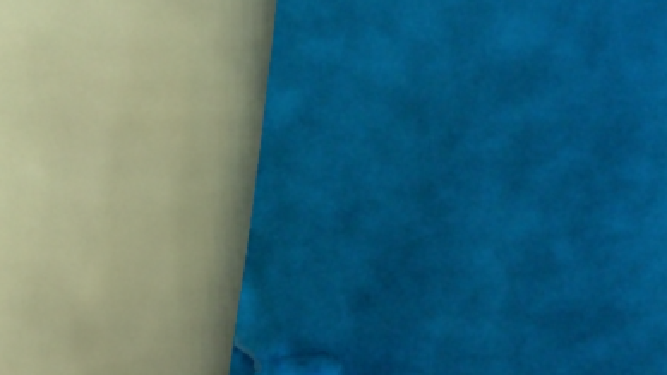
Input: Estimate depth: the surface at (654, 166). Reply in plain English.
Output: Along the camera's viewing axis, the surface at (654, 166) is 7.2 centimetres out.
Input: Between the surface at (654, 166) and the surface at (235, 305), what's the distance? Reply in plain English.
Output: distance from the surface at (654, 166) to the surface at (235, 305) is roughly 3.7 centimetres
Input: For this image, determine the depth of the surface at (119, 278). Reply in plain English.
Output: The surface at (119, 278) has a depth from the camera of 8.5 centimetres.
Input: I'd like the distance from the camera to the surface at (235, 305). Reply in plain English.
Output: Along the camera's viewing axis, the surface at (235, 305) is 8.5 centimetres out.
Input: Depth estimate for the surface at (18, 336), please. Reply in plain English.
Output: From the viewpoint of this photo, the surface at (18, 336) is 8.9 centimetres away.
